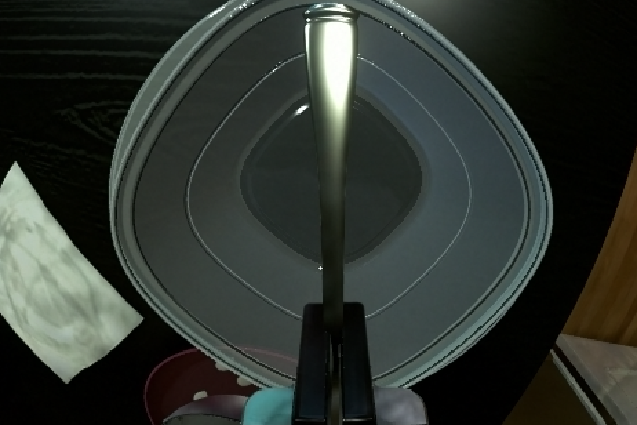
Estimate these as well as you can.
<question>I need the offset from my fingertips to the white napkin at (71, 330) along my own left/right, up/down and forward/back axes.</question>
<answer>Left by 22.5 cm; down by 14.2 cm; forward by 8.3 cm.</answer>
